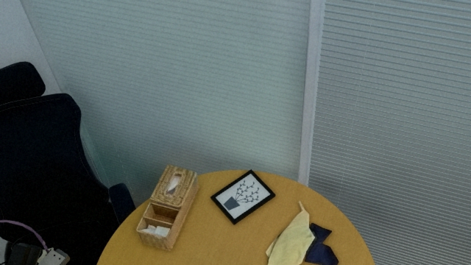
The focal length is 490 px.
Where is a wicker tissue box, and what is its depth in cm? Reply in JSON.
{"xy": [155, 213], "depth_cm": 188.4}
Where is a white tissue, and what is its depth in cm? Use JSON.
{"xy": [159, 230], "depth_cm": 176.7}
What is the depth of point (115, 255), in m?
1.80
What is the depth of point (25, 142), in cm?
212.3
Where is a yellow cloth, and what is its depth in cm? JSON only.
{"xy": [288, 239], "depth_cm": 177.9}
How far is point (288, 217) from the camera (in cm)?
186.5
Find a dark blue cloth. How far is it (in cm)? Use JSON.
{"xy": [318, 249], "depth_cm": 175.1}
